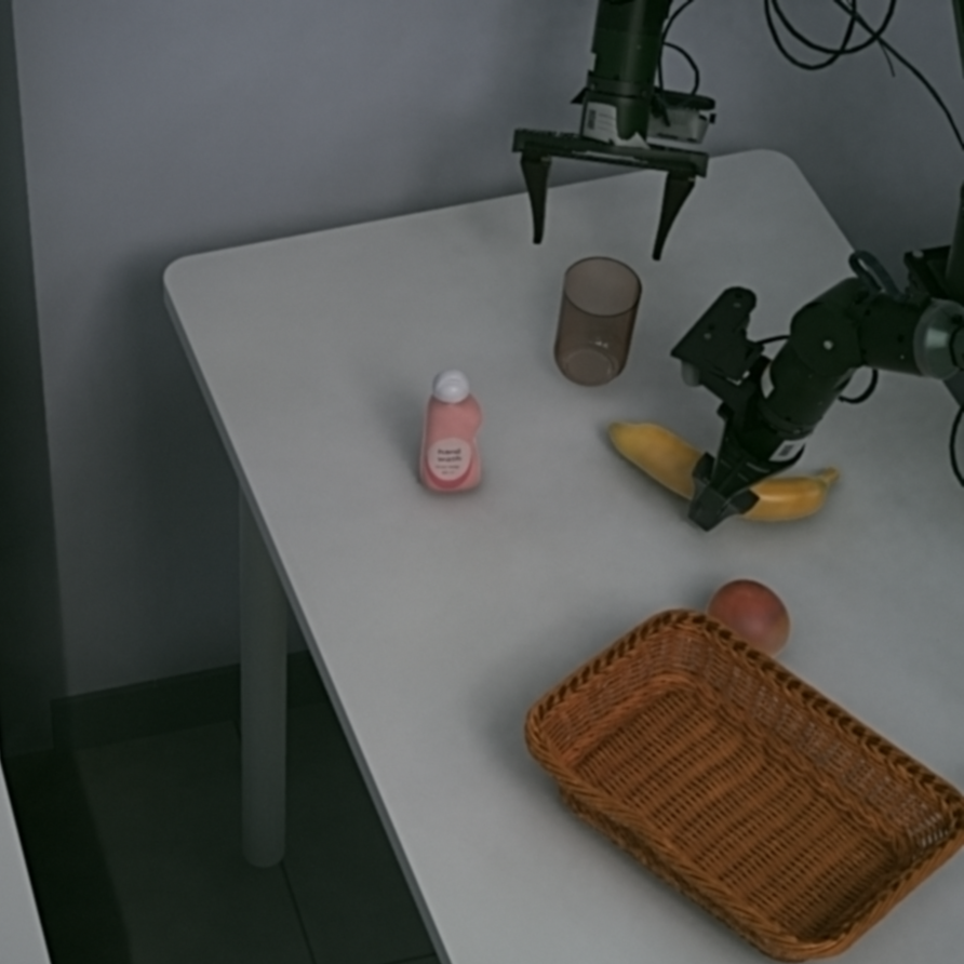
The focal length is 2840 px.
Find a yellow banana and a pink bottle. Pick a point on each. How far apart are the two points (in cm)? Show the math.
Yellow banana: pixel (671, 463), depth ≈ 228.3 cm
Pink bottle: pixel (453, 459), depth ≈ 227.3 cm
Difference across the image ≈ 17.6 cm
Depth difference = 228.3 − 227.3 = 1.0 cm
Total distance = √(difference across the image² + depth difference²) = √(17.6² + 1.0²) = 17.6 cm
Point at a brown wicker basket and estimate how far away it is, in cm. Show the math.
Location: (812, 793)
Opposite edges: (579, 667), (901, 901)
Apparent size = √((901 − 579)² + (901 − 667)²) = 398 px
Physical size ≈ 29.4 cm
Depth = focal length × physical size / apparent size = 2840 × 29.4 / 398 = 209.8 cm
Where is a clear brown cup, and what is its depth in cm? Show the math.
Location: (590, 308)
Opposite edges: (587, 386), (606, 257)
Apparent size = √((606 − 587)² + (386 − 257)²) = 130 px
Physical size ≈ 11.5 cm
Depth = focal length × physical size / apparent size = 2840 × 11.5 / 130 = 251.2 cm
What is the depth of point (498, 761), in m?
2.110
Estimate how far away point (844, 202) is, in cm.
282.2
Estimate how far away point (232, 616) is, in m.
3.001
